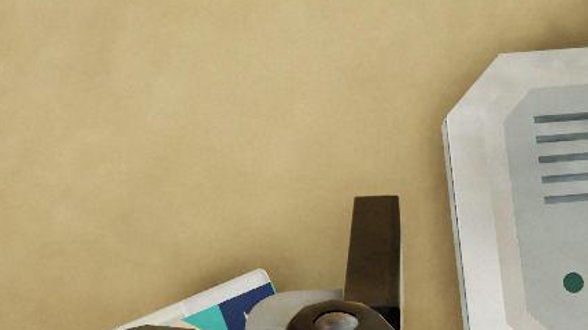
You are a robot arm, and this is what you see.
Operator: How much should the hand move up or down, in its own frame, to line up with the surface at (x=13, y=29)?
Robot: up 2.3 cm
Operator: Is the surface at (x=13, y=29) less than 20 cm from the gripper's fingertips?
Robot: yes
